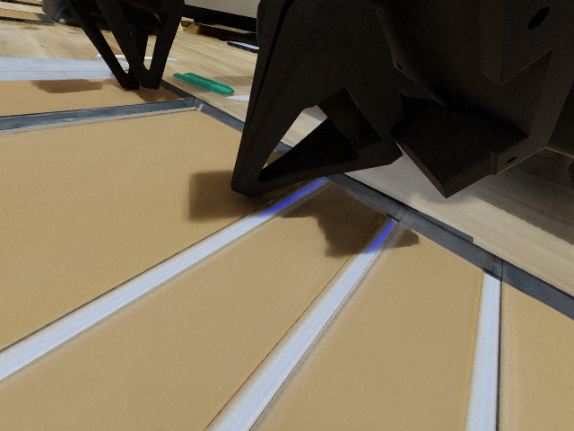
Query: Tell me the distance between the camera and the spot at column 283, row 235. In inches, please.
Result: 4.0 inches
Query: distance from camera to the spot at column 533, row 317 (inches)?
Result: 3.3 inches
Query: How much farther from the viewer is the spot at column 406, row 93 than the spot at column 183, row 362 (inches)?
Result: 4.9 inches
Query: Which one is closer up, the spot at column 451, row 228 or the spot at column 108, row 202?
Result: The spot at column 108, row 202
